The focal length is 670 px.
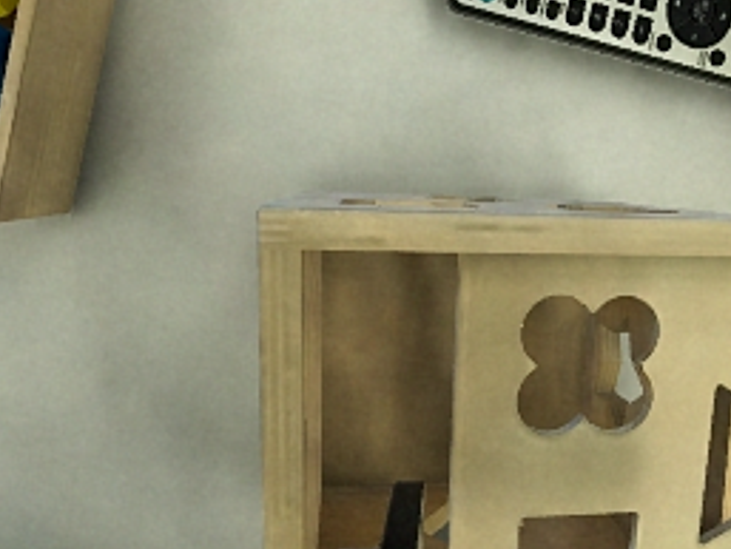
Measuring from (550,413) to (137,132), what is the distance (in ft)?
0.70

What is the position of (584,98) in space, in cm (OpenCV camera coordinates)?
(10.0, -7.9, 28.8)

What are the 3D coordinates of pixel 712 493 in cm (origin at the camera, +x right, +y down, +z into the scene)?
(10.7, 6.7, 18.9)

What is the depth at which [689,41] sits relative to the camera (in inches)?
10.36

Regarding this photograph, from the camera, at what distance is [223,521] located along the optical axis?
31.2 centimetres

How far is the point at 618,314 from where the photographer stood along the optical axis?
0.26 metres

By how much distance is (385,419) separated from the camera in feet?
0.98

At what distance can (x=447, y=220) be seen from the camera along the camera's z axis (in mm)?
154

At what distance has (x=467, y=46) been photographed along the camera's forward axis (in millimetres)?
284

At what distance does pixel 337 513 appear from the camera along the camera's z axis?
10.99 inches

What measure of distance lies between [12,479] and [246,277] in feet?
0.42

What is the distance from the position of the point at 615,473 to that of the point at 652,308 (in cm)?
4.7

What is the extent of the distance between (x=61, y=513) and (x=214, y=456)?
67 mm

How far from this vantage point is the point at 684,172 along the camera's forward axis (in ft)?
0.96

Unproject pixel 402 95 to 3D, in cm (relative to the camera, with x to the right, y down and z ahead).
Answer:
(1.9, -7.6, 28.7)

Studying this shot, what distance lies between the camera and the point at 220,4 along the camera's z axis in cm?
28.0
